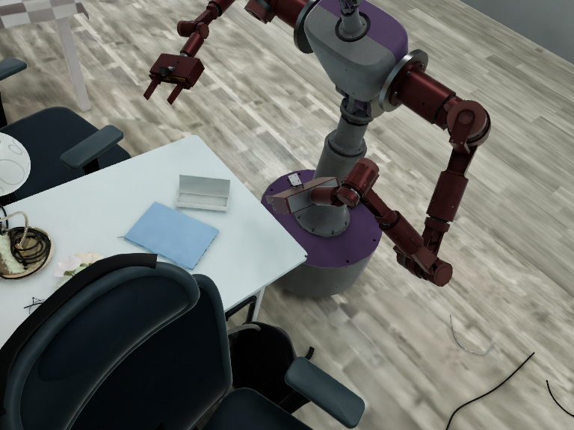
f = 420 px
The range offset of the glasses case at pixel 215,190 beyond the table lamp at pixel 25,258 is twenty-five centimetres.
The range offset of pixel 537,348 beyond the blue notebook at pixel 185,237 is eighty-one centimetres.
The range offset of pixel 445,244 beyond pixel 241,233 is one hundred seven centimetres.
The range offset of pixel 131,184 beyond pixel 0,155 is forty-two centimetres.
In camera coordinates, pixel 566,342 has a depth of two hundred one centimetres.
A straight line from the glasses case at pixel 215,190 to the table lamp at pixel 25,258 would be fifty-two centimetres long.
